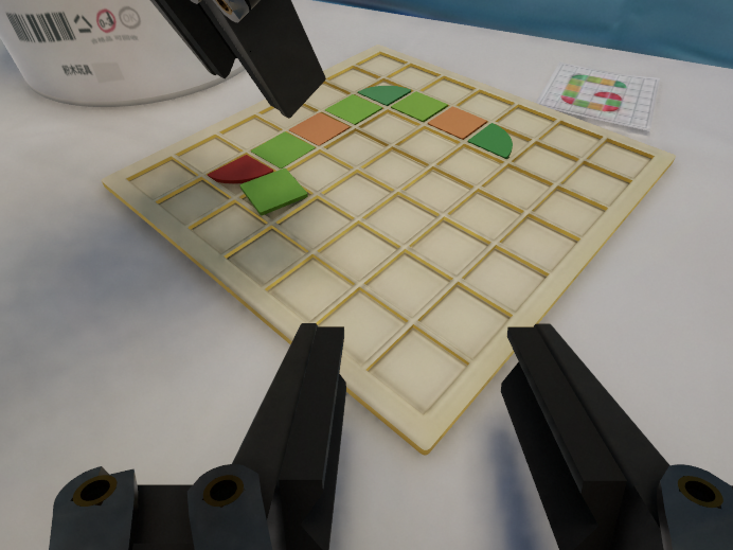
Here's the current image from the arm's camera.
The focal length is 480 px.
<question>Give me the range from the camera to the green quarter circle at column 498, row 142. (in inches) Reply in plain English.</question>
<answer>It's 10.7 inches away.</answer>
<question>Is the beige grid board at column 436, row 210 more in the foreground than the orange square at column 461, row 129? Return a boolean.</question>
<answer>true</answer>
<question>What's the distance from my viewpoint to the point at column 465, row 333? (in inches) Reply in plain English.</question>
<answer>About 7.4 inches.</answer>
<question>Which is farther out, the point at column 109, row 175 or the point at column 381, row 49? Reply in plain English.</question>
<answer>It's the point at column 381, row 49.</answer>
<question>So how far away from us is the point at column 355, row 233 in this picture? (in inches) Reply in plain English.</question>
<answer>The camera is 9.0 inches from the point at column 355, row 233.</answer>
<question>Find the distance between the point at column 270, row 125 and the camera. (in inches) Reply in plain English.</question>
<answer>11.6 inches or so.</answer>
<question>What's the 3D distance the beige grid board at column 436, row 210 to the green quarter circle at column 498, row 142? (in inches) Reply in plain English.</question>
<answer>Just about 2.8 inches.</answer>
